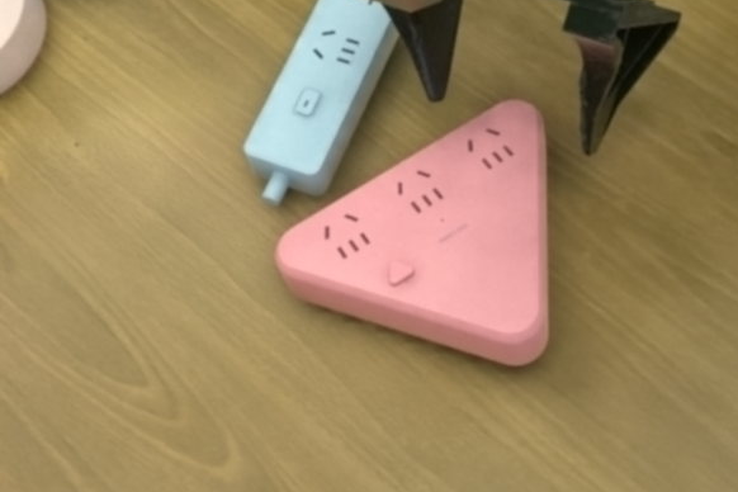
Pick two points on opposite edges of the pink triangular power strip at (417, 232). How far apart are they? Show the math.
Actual size ≈ 12.6 cm
Edge pixels: (285, 232), (546, 232)
Size in the image = 546 - 285 = 261 px
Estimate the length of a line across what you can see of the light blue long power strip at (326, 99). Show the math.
Actual size ≈ 4.8 cm
Edge pixels: (279, 76), (360, 116)
Size in the image = sqrt((360 - 279)^2 + (116 - 76)^2) = 90 px
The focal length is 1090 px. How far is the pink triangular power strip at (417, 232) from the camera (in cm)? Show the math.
Distance from the camera = focal length * actual size / size in the image = 1090 * 12.6 / 261 = 52.6 cm
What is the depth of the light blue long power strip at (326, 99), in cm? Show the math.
Distance from the camera = focal length * actual size / size in the image = 1090 * 4.8 / 90 = 58.1 cm
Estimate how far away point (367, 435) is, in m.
0.517
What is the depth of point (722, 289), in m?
0.550
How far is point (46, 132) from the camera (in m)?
0.591
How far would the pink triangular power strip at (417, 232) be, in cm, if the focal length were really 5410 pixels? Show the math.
Distance from the camera = focal length * actual size / size in the image = 5410 * 12.6 / 261 = 261.2 cm
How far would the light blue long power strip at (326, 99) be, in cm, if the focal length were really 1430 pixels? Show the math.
Distance from the camera = focal length * actual size / size in the image = 1430 * 4.8 / 90 = 76.3 cm
